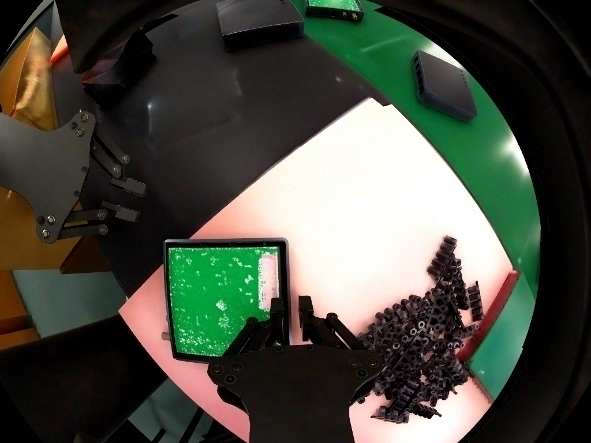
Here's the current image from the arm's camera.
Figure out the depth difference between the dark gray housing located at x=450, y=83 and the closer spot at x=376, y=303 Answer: Depth difference is 69 millimeters.
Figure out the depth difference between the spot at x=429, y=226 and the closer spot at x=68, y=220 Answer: Depth difference is 120 millimeters.
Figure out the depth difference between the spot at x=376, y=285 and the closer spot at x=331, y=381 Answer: Depth difference is 118 millimeters.
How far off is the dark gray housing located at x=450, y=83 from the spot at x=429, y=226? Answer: Looks like 269 millimeters.
